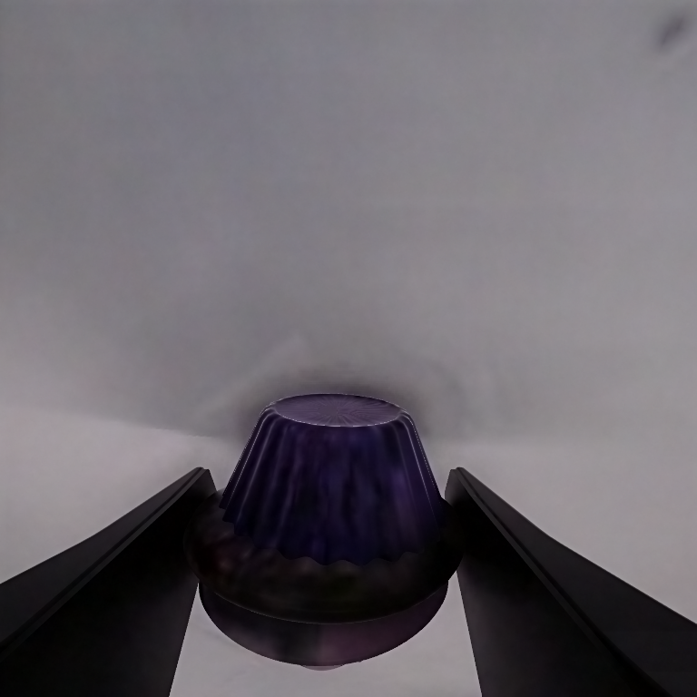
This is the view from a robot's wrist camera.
Please report how much more distance separates the camera from the point at (110, 330) than from the point at (239, 626). Report lengths in centimetres. Roughly is fine.
The gap is 3 centimeters.
Along the viewing direction, how far away is the cupcake at pixel (376, 534), in centimetres? Roughly is fine.
8 centimeters.
distance from camera to the point at (580, 289), in centimetres? Roughly is fine.
11 centimeters from the camera.
Length of the straight line joining the point at (580, 289) and the cupcake at pixel (376, 534), in centimetres? Roughly is fine.
About 7 centimeters, straight-line.
Please determine how far apart the point at (239, 626) and the point at (112, 446) are. Report lengths in centimetres. Roughly is fine.
Somewhere around 7 centimeters.
how far away is the point at (204, 1) from the camera in this shot
Report lengths in centimetres. Roughly is fine.
About 9 centimeters.
Distance between the point at (421, 597) and the point at (110, 330) please
Report lengths in centimetres. Roughly is fine.
I get 9 centimeters.
